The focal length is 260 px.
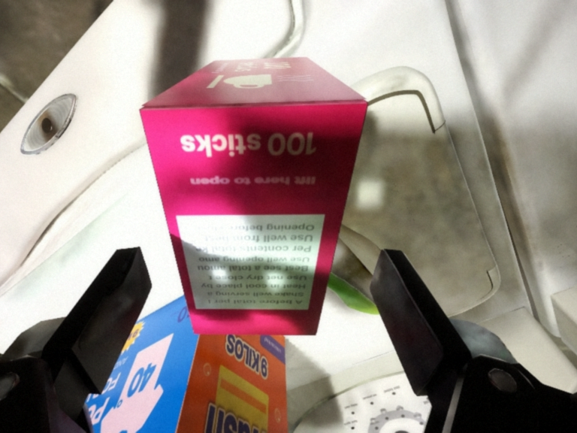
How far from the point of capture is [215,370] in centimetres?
24.6

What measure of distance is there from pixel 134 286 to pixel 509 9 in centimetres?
29.1

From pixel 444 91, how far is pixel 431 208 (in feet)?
0.34

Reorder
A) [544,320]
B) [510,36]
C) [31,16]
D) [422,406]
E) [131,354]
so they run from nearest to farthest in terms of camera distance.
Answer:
[510,36]
[131,354]
[422,406]
[544,320]
[31,16]

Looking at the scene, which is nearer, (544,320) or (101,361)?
(101,361)

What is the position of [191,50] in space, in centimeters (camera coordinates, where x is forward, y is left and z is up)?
(21.6, 8.3, 14.0)

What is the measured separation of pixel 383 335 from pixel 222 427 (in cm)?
26.1

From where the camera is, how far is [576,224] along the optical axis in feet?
1.03

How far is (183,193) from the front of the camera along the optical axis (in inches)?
3.66

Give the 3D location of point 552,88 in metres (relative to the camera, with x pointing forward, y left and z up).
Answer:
(0.231, -0.213, 0.104)

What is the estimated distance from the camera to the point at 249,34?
0.21 metres

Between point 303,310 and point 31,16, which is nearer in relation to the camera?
point 303,310

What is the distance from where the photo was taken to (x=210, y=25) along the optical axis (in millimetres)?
210

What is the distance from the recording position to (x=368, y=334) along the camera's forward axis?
393mm

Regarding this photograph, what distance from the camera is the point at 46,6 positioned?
2.703 feet

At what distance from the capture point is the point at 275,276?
119 millimetres

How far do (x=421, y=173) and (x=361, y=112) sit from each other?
0.19 meters
